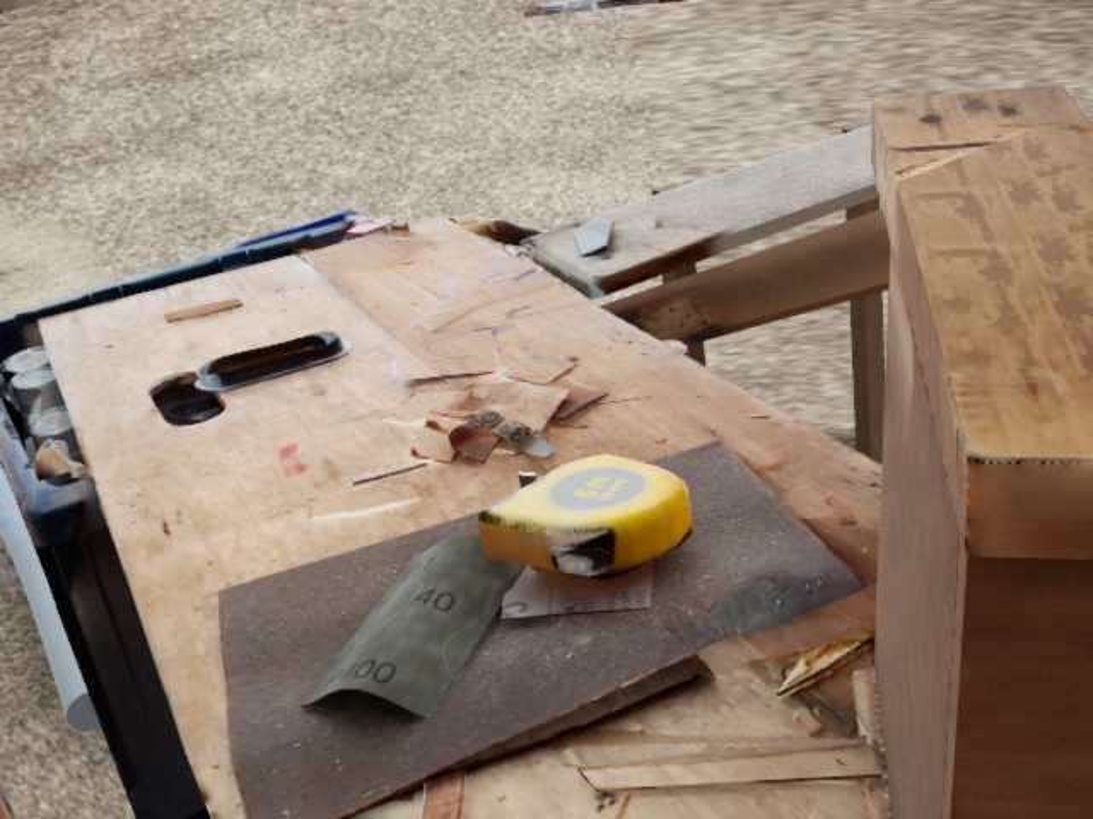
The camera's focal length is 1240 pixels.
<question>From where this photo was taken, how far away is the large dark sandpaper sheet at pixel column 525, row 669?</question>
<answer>20.6 inches or so.</answer>
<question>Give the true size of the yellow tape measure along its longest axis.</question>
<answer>close to 3.9 inches</answer>
